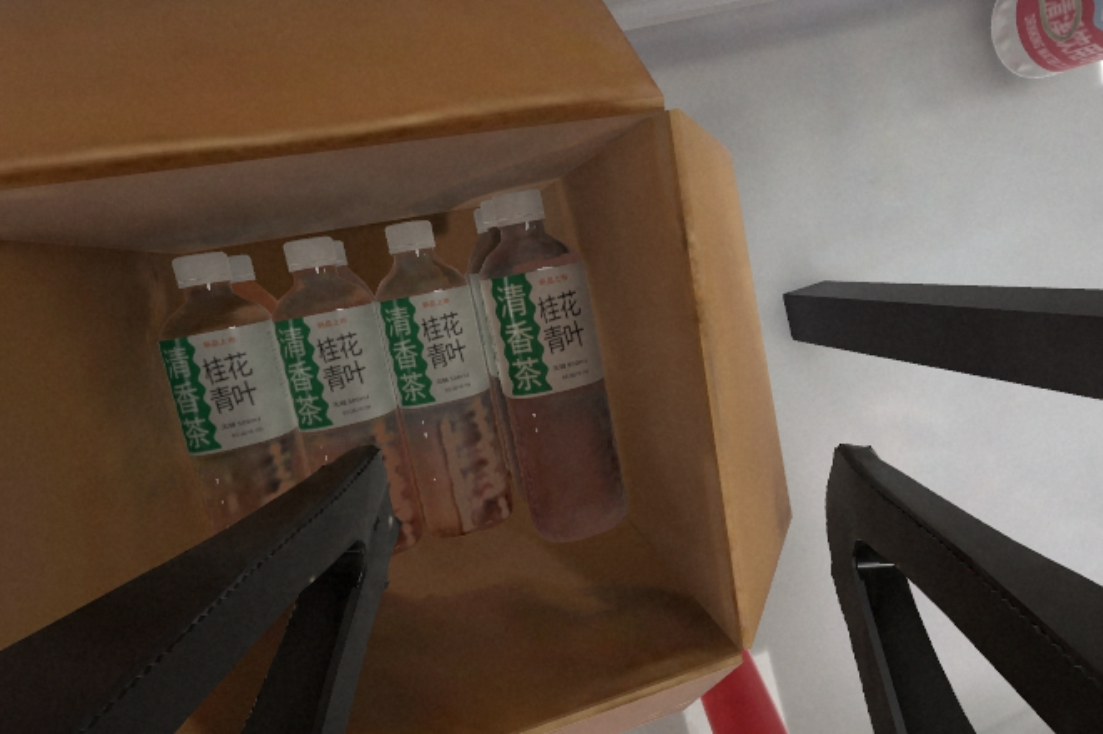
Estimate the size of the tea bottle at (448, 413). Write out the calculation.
True size ~ 18.4 cm
Opposite edges: (412, 250), (475, 533)
Size in pixels = sqrt((475 - 412)**2 + (533 - 250)**2) = 290 px
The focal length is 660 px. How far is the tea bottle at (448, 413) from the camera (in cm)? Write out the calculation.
Depth = focal length * true size / size in pixels = 660 * 18.4 / 290 = 41.9 cm
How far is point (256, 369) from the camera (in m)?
0.384
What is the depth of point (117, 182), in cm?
19.2
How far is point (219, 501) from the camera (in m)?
0.383
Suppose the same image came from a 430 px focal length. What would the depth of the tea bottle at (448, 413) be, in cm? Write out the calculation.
Depth = focal length * true size / size in pixels = 430 * 18.4 / 290 = 27.3 cm
